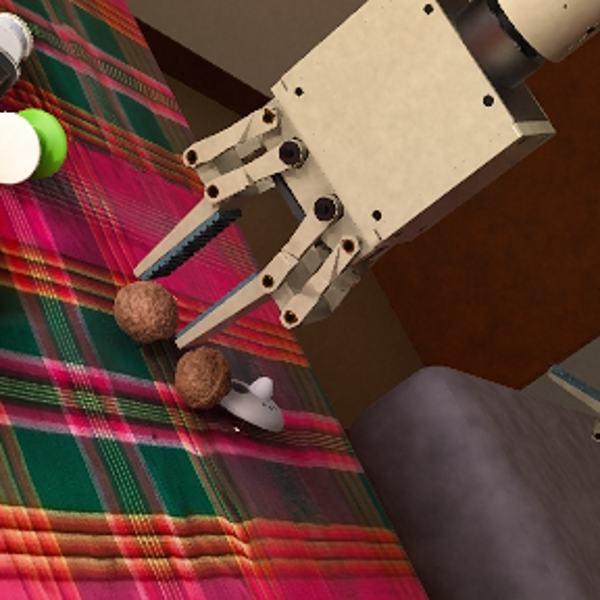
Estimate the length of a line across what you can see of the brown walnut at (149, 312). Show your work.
True span ≈ 3.1 cm
Endpoints: (114, 312), (179, 312)
Apparent span = 179 − 114 = 65 px
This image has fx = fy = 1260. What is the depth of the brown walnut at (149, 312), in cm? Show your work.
Distance from the camera = focal length × true span / apparent span = 1260 × 3.1 / 65 = 60.1 cm
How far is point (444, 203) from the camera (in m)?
0.511
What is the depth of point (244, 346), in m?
0.733
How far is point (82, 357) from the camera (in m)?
0.582
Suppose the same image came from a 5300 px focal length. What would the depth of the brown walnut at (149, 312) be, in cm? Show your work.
Distance from the camera = focal length × true span / apparent span = 5300 × 3.1 / 65 = 252.8 cm
